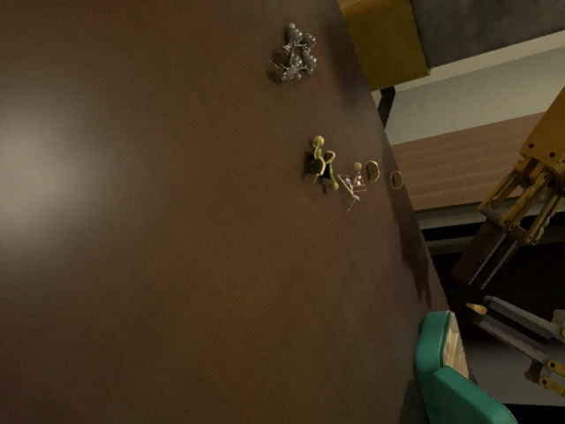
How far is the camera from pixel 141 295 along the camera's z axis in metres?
0.17

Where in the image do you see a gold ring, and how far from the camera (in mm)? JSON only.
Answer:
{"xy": [373, 165], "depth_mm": 416}

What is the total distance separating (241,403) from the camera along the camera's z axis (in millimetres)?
211

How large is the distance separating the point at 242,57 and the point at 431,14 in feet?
2.02

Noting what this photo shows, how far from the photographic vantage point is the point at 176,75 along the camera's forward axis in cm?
20.5

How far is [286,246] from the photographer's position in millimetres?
268

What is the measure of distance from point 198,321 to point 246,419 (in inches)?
2.18

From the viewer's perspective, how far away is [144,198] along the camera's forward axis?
178 mm

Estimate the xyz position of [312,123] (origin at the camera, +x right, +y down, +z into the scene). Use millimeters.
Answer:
(21, -62, 327)

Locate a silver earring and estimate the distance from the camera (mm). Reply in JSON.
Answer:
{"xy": [296, 64], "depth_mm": 283}

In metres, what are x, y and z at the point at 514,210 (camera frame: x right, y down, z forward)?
(0.230, -0.001, 0.464)

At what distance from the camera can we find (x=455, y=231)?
77.65 inches

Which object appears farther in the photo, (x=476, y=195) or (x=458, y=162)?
(x=458, y=162)

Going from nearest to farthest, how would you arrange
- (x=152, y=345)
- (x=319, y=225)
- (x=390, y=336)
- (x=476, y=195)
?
(x=152, y=345), (x=319, y=225), (x=390, y=336), (x=476, y=195)

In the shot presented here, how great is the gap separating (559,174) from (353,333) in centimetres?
29.1

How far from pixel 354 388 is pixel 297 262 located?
0.11m

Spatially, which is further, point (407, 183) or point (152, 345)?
point (407, 183)

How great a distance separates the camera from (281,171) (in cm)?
27.6

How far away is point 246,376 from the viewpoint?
8.56 inches
